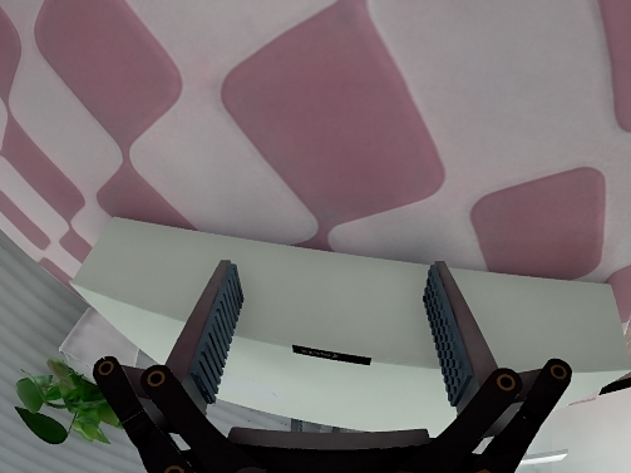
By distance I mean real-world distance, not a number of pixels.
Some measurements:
(1) How far is the spot at pixel (228, 295) from the spot at pixel (464, 316)?
Solution: ~0.095 m
(2) Does the camera see the spot at pixel (464, 316) from a shorter distance than the spot at pixel (77, 424)? (Y/N)
Solution: Y
(3) Straight-line distance, the spot at pixel (77, 424) to the spot at pixel (359, 260)?
Solution: About 0.448 m, straight-line.
(4) What distance separates the spot at pixel (228, 295) from the camera?
Solution: Roughly 0.139 m from the viewpoint.
(5) What's the distance to the spot at pixel (217, 290) from the camera position?
Solution: Somewhere near 0.133 m.
(6) Less than 0.1 m from the camera: is that where the spot at pixel (162, 249) is? (Y/N)
Solution: N
(7) Estimate, in the real 3D scene, the distance from the spot at pixel (162, 249) to the spot at pixel (118, 266).
Solution: Close to 0.030 m.
(8) what depth is the spot at pixel (359, 260) at
Solution: I'd estimate 0.172 m.
